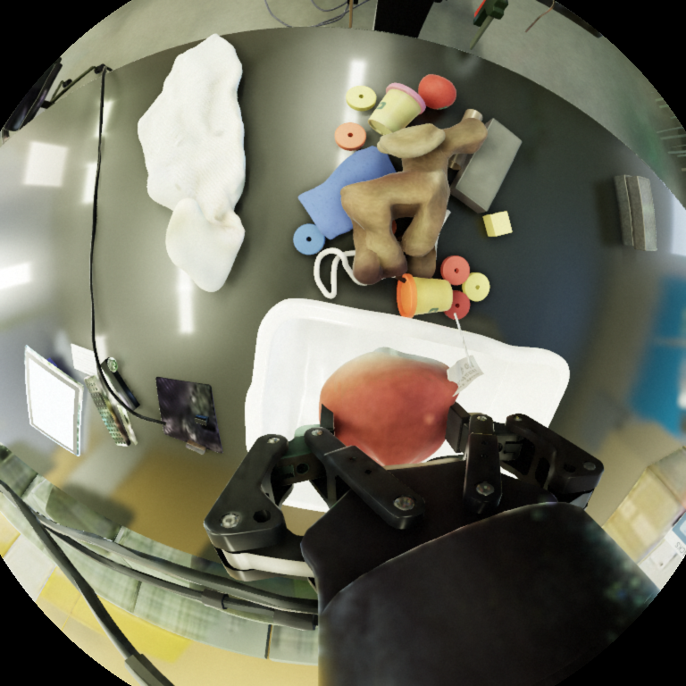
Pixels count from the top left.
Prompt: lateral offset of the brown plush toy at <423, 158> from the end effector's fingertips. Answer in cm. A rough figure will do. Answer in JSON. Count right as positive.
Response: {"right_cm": 6}

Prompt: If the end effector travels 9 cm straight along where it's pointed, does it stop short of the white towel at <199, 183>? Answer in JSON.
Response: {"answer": true}

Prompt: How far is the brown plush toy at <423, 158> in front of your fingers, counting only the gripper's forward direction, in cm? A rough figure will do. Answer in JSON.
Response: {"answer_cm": 10}

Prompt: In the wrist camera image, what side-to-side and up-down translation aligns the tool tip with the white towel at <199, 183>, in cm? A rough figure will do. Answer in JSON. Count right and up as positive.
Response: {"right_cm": -18, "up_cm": 20}

